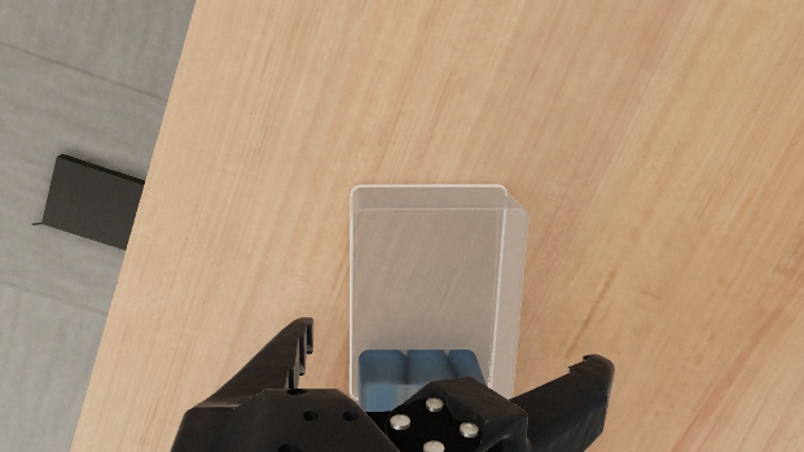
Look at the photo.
fingertip aim correction toward pixel <707, 171> ... 12 centimeters to the right, 5 centimeters up
TCP delta to the clear plastic container at <407, 253> ... 2 centimeters to the right, 2 centimeters up, 2 centimeters forward
axial distance tip to pixel <707, 171> ... 2 centimeters
